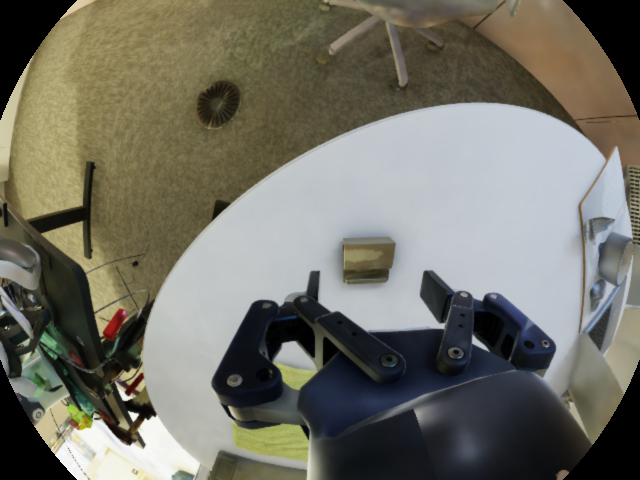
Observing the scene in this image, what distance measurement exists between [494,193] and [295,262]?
0.212m

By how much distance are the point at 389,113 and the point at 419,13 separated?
50.2 cm

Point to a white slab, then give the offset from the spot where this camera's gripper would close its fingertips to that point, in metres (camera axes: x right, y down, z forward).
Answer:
(585, 219), offset (0.345, -0.057, 0.013)

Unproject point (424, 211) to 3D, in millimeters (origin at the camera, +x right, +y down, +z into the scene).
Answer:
(95, -26, 198)

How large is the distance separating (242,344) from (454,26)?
1.372m

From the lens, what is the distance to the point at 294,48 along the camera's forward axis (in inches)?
29.10

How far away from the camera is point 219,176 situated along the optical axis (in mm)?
893

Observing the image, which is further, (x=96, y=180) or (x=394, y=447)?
(x=96, y=180)

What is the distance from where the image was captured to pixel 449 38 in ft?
2.225

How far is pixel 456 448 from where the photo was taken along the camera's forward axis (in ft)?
0.072

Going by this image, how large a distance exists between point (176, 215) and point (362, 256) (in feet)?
3.384

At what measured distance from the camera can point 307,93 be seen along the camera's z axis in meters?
0.796

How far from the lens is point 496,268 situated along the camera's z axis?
21.0cm

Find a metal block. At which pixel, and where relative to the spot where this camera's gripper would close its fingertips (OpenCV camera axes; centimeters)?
[377, 262], offset (1.2, -0.8, 2.9)

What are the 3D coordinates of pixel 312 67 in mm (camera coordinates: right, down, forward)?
(-30, -688, 764)

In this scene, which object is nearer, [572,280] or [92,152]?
[572,280]

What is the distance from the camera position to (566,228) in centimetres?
19.2

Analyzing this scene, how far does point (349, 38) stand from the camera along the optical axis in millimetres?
622

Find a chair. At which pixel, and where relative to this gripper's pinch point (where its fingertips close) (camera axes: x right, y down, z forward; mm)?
[382, 10], offset (99, -527, 159)

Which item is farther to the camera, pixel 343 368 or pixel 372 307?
pixel 372 307
